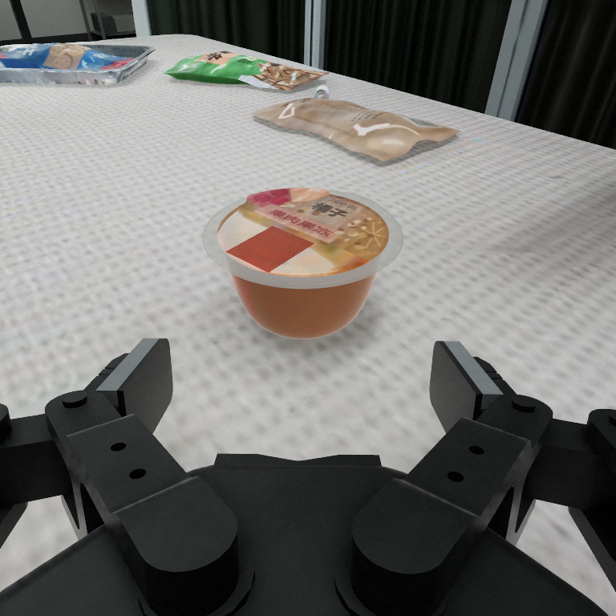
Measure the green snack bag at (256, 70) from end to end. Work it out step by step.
True size ≈ 19.2 cm
Edge pixels: (177, 63), (320, 77)
Size in the image = √((320 - 177)² + (77 - 63)²) = 144 px
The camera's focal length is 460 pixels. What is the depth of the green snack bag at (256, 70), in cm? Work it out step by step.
Depth = focal length · true size / size in the image = 460 · 19.2 / 144 = 61.3 cm
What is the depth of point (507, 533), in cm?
8.5
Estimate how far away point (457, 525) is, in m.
0.059
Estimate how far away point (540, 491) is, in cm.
10.1
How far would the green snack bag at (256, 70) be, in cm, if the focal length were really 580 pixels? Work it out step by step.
Depth = focal length · true size / size in the image = 580 · 19.2 / 144 = 77.3 cm
